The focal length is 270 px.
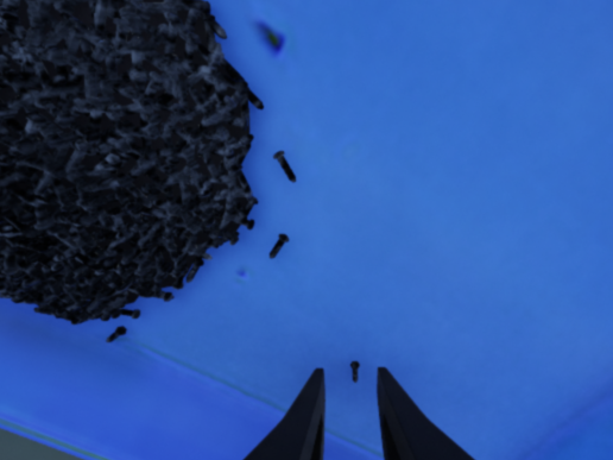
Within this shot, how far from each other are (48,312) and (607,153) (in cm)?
19.6

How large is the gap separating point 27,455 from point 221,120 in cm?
19.4

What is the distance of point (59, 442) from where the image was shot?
0.10 meters

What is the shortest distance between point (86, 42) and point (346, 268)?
0.09 m

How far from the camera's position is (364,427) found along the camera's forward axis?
115mm

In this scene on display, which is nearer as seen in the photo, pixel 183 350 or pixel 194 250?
pixel 194 250

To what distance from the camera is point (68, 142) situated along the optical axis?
0.08m

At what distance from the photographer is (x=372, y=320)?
10.0 cm

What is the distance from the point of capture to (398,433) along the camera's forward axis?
6.2 centimetres

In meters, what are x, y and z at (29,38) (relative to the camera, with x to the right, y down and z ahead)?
(-0.060, -0.042, 0.072)

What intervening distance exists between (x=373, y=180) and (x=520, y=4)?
58 millimetres

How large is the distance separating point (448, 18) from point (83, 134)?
0.10 metres

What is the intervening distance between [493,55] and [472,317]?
8.5 centimetres

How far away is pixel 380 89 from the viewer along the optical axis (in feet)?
0.26

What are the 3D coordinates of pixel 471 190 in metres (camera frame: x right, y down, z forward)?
(0.055, -0.013, 0.083)

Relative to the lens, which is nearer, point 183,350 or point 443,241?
point 443,241

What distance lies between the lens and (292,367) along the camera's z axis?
0.11 metres

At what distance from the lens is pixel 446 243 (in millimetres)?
88

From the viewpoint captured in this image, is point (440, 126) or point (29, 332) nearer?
point (440, 126)

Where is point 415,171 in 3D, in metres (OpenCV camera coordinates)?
(0.036, -0.018, 0.084)

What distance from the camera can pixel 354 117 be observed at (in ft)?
0.27
